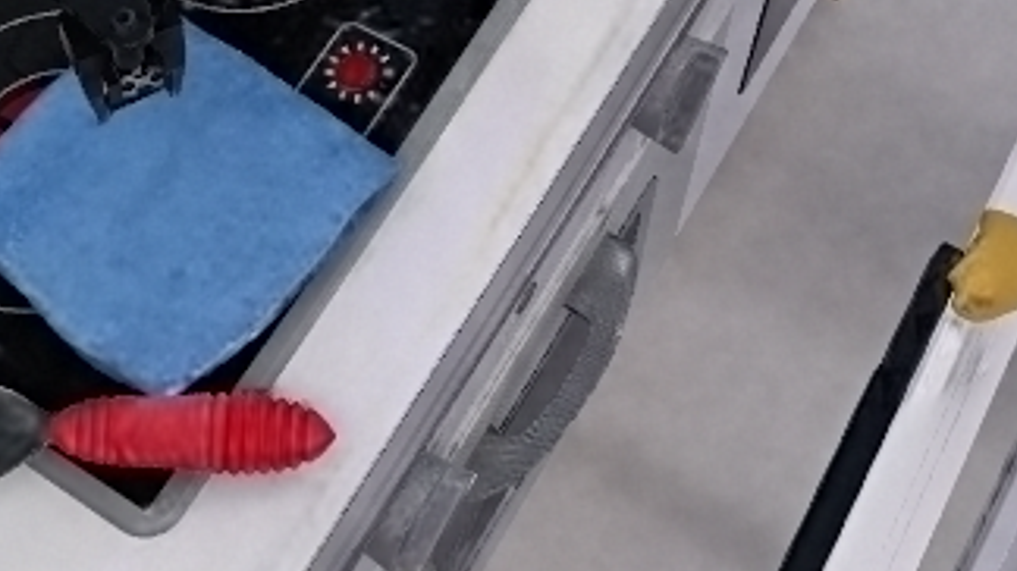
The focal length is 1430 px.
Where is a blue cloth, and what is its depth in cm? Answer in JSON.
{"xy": [111, 265], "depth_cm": 44.2}
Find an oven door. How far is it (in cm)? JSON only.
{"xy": [616, 274], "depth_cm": 59.3}
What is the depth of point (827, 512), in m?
0.374
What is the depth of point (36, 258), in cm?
44.4
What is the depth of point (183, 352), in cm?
42.8
